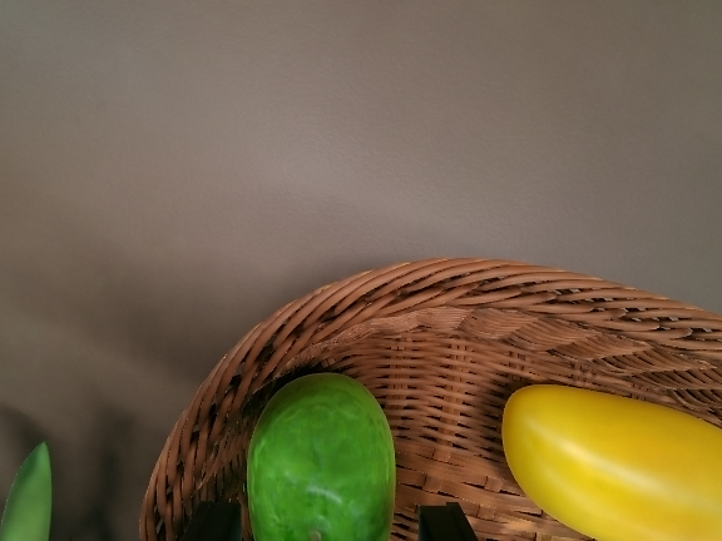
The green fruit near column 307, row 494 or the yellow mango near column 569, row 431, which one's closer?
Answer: the green fruit
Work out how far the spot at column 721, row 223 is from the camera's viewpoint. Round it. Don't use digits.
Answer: twenty-three centimetres
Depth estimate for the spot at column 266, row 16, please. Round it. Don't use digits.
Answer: twenty centimetres
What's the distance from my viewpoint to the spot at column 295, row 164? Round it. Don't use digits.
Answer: twenty-one centimetres
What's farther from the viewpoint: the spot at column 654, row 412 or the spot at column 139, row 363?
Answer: the spot at column 139, row 363
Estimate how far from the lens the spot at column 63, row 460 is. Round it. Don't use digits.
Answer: twenty-one centimetres
